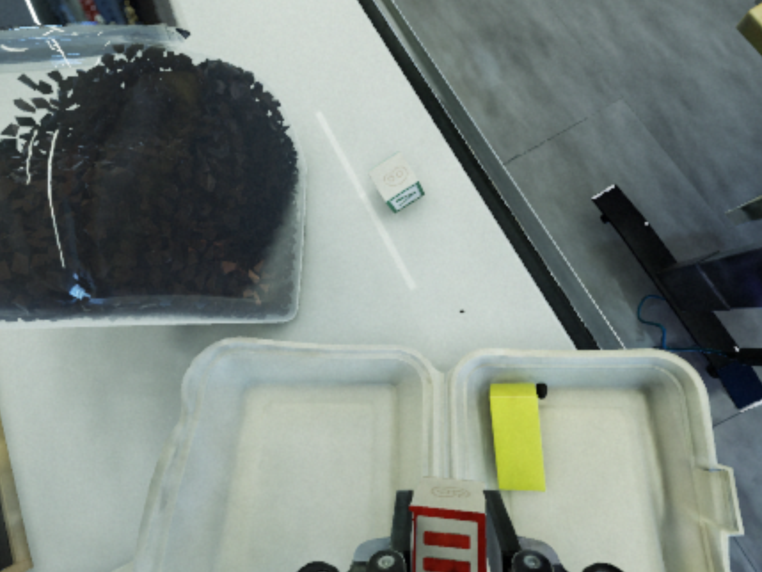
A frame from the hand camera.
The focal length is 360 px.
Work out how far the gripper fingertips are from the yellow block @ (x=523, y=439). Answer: 0.094 m
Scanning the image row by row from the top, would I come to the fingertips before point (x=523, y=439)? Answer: no
